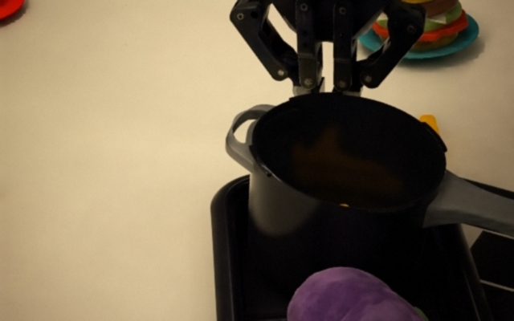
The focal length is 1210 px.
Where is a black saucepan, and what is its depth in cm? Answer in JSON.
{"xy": [302, 138], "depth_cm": 76.2}
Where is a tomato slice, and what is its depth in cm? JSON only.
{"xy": [446, 31], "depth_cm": 97.0}
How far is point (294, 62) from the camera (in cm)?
81.7
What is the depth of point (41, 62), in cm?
98.9
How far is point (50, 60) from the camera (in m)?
0.992
